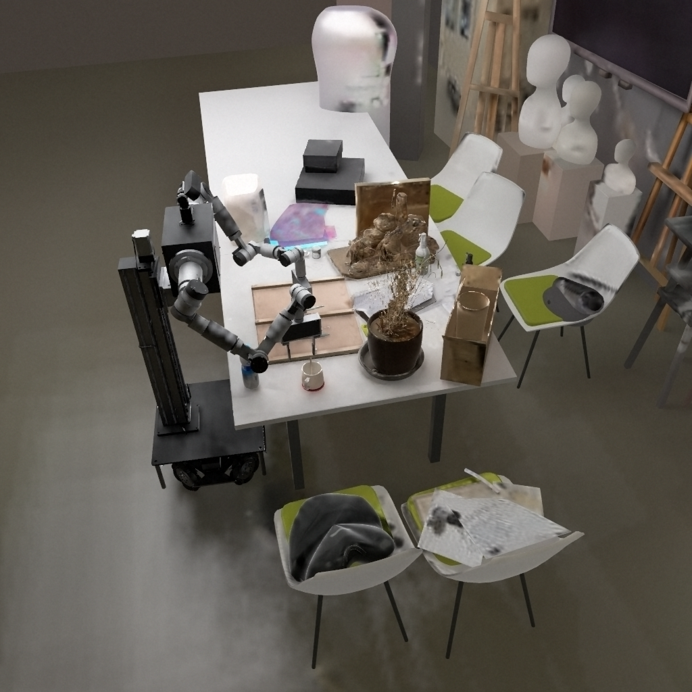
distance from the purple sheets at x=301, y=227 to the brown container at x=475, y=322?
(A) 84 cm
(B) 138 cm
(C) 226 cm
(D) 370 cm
(B)
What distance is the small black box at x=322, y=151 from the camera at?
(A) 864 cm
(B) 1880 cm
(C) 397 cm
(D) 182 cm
(C)
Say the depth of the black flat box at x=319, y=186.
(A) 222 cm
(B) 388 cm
(B)
